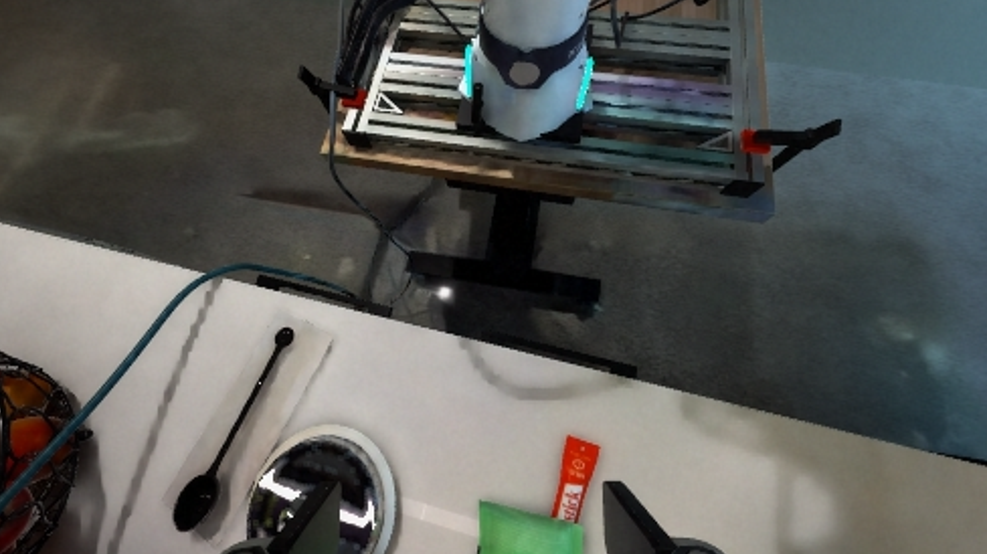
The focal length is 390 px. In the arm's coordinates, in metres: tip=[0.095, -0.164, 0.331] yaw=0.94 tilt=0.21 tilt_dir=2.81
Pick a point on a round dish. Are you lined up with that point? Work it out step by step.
Round dish: at (379, 459)
Spot straight below the gripper: (487, 418)
Error right in the picture ≈ -0.111 m
Error up in the picture ≈ -0.038 m
Picture right, in the arm's axes = (cos(yaw), sin(yaw)) = (cos(0.94), sin(0.94)) = (0.590, 0.808)
Picture up, in the arm's axes = (-sin(yaw), cos(yaw)) = (-0.808, 0.590)
Move = error right × picture right + error up × picture up = -0.111 × (0.590, 0.808) + (-0.038) × (-0.808, 0.590) = (-0.035, -0.112) m
Goal = tip + move = (0.095, -0.164) + (-0.035, -0.112) = (0.060, -0.276) m
Distance to move = √((-0.035)² + (-0.112)²) = 0.117 m
Lined up (within 0.02 m)? 0.117 ≥ 0.02, so no
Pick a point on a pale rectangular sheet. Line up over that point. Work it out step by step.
Pale rectangular sheet: at (265, 431)
Spot straight below the gripper: (487, 418)
Error right in the picture ≈ -0.244 m
Error up in the picture ≈ -0.014 m
Picture right, in the arm's axes = (cos(yaw), sin(yaw)) = (cos(0.94), sin(0.94)) = (0.590, 0.808)
Picture up, in the arm's axes = (-sin(yaw), cos(yaw)) = (-0.808, 0.590)
Move = error right × picture right + error up × picture up = -0.244 × (0.590, 0.808) + (-0.014) × (-0.808, 0.590) = (-0.133, -0.205) m
Goal = tip + move = (0.095, -0.164) + (-0.133, -0.205) = (-0.038, -0.369) m
Distance to move = √((-0.133)² + (-0.205)²) = 0.244 m
Lined up before the move (within 0.02 m)? 0.244 ≥ 0.02, so no
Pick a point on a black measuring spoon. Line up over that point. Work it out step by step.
Black measuring spoon: at (205, 502)
Spot straight below the gripper: (487, 418)
Error right in the picture ≈ -0.296 m
Error up in the picture ≈ -0.080 m
Picture right, in the arm's axes = (cos(yaw), sin(yaw)) = (cos(0.94), sin(0.94)) = (0.590, 0.808)
Picture up, in the arm's axes = (-sin(yaw), cos(yaw)) = (-0.808, 0.590)
Move = error right × picture right + error up × picture up = -0.296 × (0.590, 0.808) + (-0.080) × (-0.808, 0.590) = (-0.110, -0.286) m
Goal = tip + move = (0.095, -0.164) + (-0.110, -0.286) = (-0.015, -0.450) m
Distance to move = √((-0.110)² + (-0.286)²) = 0.306 m
Lined up before the move (within 0.02 m)? 0.306 ≥ 0.02, so no
